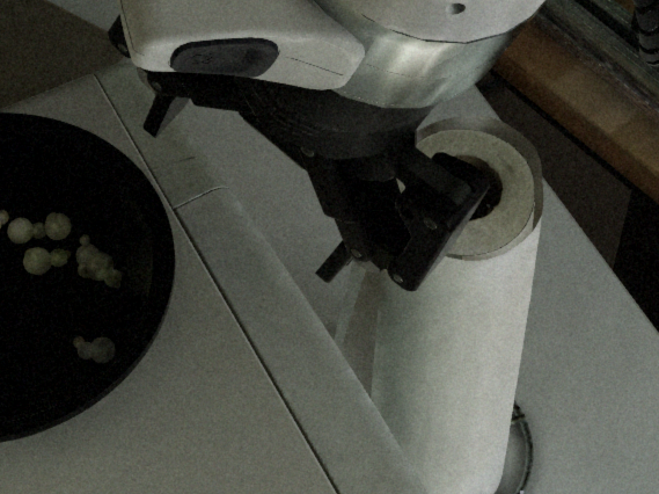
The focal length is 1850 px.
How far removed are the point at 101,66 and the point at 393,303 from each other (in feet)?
1.48

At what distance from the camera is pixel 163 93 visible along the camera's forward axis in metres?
0.70

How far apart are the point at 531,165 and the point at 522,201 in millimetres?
50

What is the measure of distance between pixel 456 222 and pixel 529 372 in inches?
24.30

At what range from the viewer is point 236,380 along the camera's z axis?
0.89 m

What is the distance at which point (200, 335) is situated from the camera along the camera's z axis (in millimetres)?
904

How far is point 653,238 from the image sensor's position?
56.42 inches

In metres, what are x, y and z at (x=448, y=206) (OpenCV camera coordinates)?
(0.042, -0.014, 0.647)

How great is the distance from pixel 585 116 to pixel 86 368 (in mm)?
587

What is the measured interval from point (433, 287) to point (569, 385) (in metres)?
0.29

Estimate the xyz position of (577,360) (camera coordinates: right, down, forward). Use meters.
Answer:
(0.167, 0.076, 1.257)

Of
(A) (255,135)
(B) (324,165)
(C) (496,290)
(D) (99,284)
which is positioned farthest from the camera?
(A) (255,135)

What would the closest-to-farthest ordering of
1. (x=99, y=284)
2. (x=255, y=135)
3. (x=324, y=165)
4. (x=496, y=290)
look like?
(x=324, y=165) → (x=99, y=284) → (x=496, y=290) → (x=255, y=135)

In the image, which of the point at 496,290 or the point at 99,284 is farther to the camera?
the point at 496,290

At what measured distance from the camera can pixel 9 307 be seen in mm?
908

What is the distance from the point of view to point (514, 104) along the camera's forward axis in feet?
7.61

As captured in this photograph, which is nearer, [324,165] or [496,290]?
[324,165]

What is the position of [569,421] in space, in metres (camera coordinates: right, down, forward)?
(0.158, 0.115, 1.231)

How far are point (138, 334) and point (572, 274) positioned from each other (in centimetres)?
52.1

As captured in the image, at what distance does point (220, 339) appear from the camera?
0.90 m

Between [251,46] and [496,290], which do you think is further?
[496,290]

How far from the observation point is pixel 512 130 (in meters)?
1.02

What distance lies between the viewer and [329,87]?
0.56 meters
